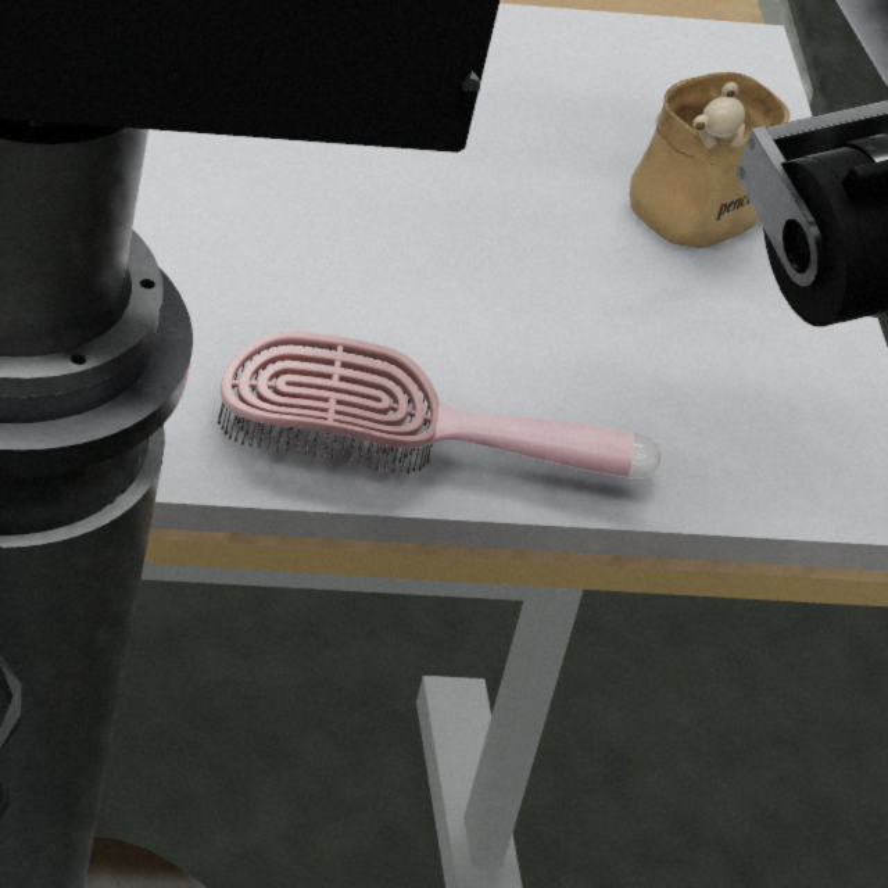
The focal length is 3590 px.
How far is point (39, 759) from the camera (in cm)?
156.8
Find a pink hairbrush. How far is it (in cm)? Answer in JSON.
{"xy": [584, 447], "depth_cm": 190.5}
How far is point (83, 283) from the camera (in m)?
1.433
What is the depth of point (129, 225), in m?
1.445
